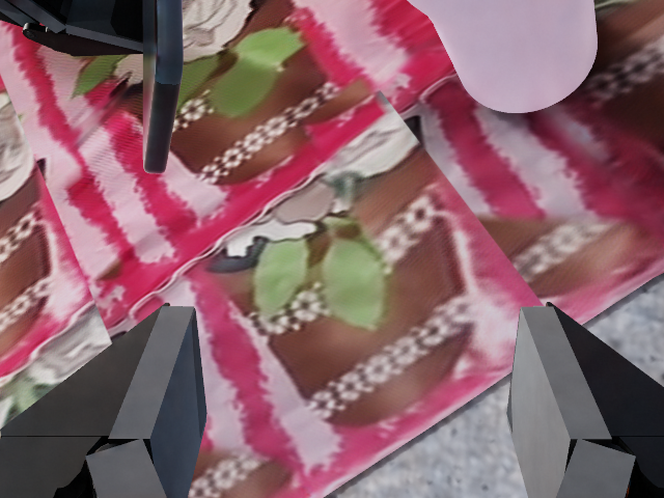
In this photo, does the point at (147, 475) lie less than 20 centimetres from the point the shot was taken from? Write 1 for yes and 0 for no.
1
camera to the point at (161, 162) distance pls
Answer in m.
Around 0.300 metres.
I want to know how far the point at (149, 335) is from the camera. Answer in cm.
Around 13.6 centimetres.
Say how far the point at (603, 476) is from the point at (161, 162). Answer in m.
Around 0.232 metres, point to point.
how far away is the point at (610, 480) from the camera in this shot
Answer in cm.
About 10.3 centimetres from the camera.
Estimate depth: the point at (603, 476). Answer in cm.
10.3 centimetres.
